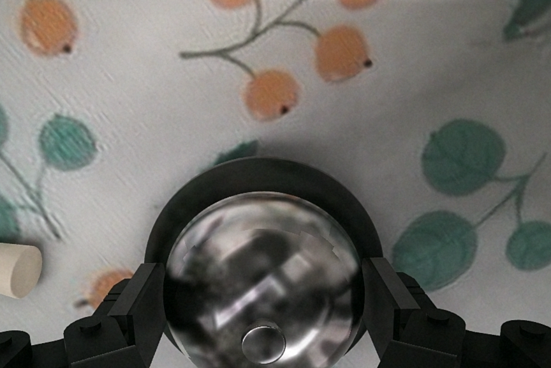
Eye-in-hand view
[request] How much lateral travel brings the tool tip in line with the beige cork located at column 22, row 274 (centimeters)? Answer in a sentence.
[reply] Laterally, the beige cork located at column 22, row 274 lies away from the gripper tips by 9.1 cm to the left.
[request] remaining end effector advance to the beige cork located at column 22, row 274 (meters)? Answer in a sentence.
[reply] Only counting the approach direction, the beige cork located at column 22, row 274 is forward of the fingertip plane by 0.017 m.
